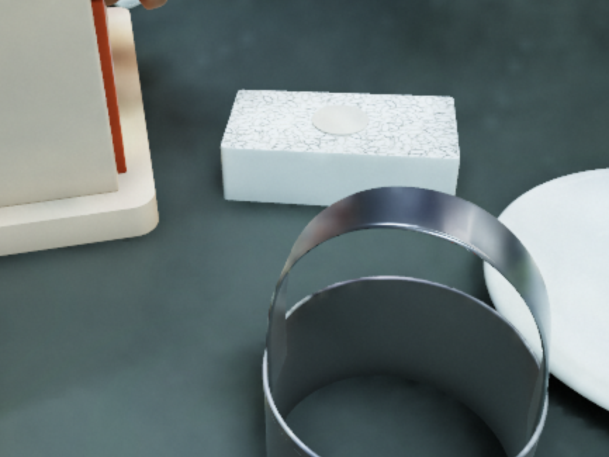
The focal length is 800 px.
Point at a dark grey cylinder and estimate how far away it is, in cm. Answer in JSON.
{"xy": [459, 343], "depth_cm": 18.0}
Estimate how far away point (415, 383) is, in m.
0.194
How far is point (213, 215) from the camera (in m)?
0.253
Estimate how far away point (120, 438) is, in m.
0.187
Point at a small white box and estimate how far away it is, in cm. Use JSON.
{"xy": [360, 149], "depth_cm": 24.0}
